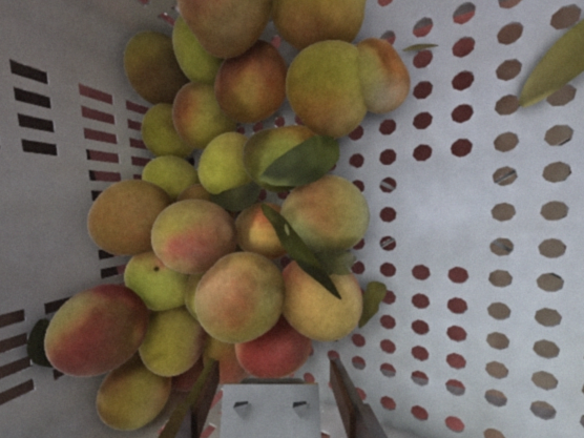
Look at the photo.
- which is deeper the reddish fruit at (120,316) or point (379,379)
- Point (379,379).
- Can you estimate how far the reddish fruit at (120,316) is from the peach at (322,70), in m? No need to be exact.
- 0.20 m.
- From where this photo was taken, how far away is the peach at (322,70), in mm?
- 150 mm.
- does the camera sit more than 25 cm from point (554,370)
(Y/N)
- N.
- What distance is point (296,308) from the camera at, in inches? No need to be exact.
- 6 in.
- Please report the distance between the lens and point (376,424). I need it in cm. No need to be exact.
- 11 cm.
